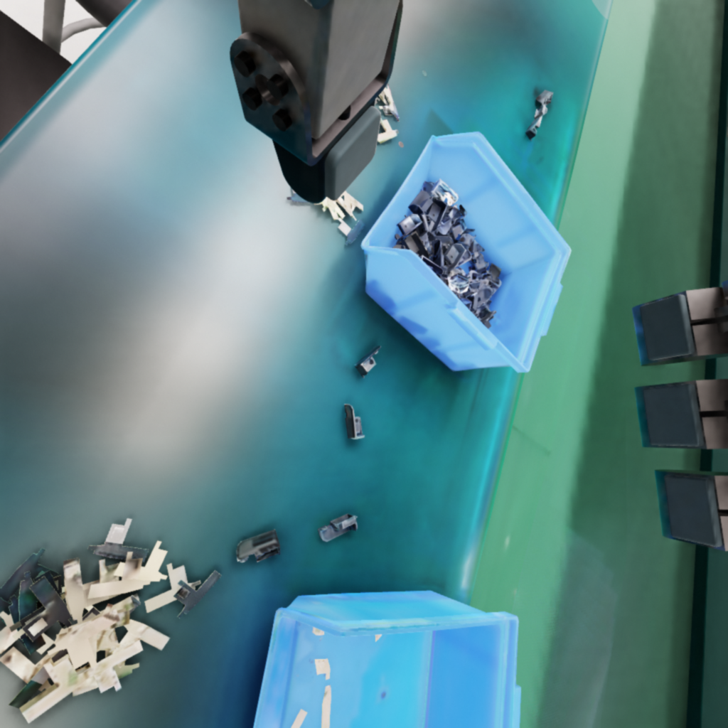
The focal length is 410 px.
**Question:** I want to know how far the pale beige strip seen at (x=111, y=678) is from point (x=163, y=678).
**Answer:** ~2.4 centimeters

**Question:** what is distance of the pale beige strip seen at (x=111, y=678) to the camera
**Answer:** ~18.1 centimeters

**Question:** Give me the range from the camera to point (x=210, y=45).
**Answer:** ~25.2 centimeters

**Question:** Which of point (x=527, y=61) and point (x=687, y=511) is at the greater distance from the camera?
**Answer:** point (x=527, y=61)

